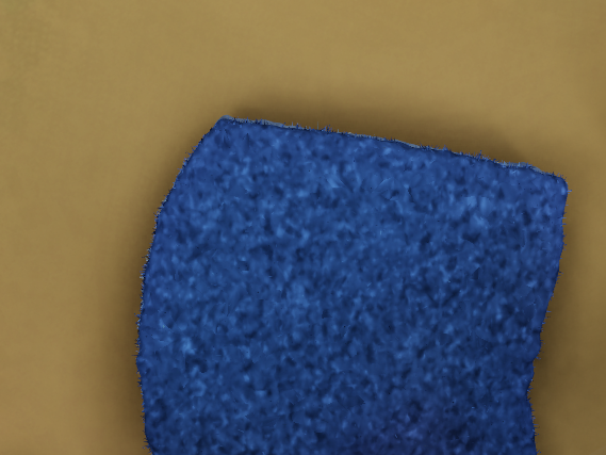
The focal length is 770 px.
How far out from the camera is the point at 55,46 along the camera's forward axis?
13.8cm

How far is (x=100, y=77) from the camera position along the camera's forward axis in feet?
0.454

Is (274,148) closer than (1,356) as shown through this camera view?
Yes

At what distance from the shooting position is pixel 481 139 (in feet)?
0.465

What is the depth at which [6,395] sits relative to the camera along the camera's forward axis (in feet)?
0.476

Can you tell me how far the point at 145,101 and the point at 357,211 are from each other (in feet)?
0.148

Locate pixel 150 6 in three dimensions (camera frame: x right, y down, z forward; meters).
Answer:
(-0.027, -0.039, 0.137)

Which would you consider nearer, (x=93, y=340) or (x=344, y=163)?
(x=344, y=163)

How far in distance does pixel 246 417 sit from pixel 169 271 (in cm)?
2.7

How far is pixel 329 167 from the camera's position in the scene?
0.404 ft

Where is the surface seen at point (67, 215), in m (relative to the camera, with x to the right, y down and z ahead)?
(-0.043, -0.002, 0.141)

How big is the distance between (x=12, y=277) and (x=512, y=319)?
0.295ft

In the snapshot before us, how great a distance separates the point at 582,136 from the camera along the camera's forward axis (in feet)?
0.465

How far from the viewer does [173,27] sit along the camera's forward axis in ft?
0.450

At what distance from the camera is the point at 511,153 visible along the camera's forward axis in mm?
142

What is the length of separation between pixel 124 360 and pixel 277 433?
0.119 feet

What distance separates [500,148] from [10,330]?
9.7 centimetres

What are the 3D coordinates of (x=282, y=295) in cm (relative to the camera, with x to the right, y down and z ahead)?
(-0.3, 1.1, 12.5)

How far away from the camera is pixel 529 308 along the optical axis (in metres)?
0.126

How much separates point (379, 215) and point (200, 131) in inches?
1.51
